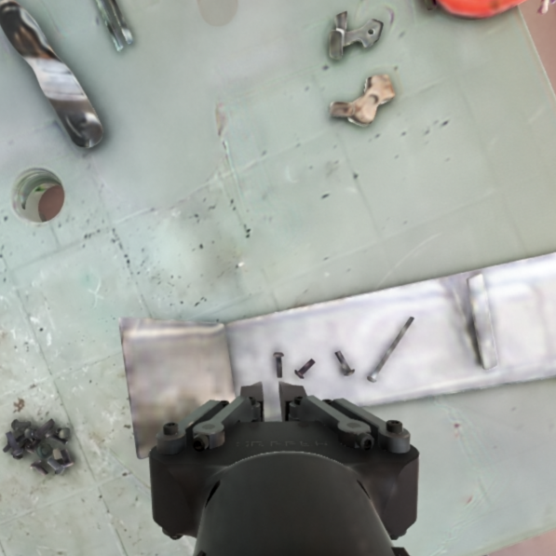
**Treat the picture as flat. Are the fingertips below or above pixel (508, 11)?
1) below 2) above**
1

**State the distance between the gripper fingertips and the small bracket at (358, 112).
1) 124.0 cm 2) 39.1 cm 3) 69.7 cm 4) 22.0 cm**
4

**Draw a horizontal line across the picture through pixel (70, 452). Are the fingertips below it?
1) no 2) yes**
1

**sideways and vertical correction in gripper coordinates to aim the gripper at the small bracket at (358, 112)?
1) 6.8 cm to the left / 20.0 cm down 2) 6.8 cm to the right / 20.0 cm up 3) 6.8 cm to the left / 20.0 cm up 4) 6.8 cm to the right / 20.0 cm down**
2

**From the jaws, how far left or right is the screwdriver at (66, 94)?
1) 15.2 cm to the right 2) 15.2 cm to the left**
2

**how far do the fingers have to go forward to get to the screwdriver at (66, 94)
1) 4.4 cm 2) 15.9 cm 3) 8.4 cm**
1

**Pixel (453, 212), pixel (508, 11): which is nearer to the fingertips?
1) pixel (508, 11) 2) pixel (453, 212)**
2

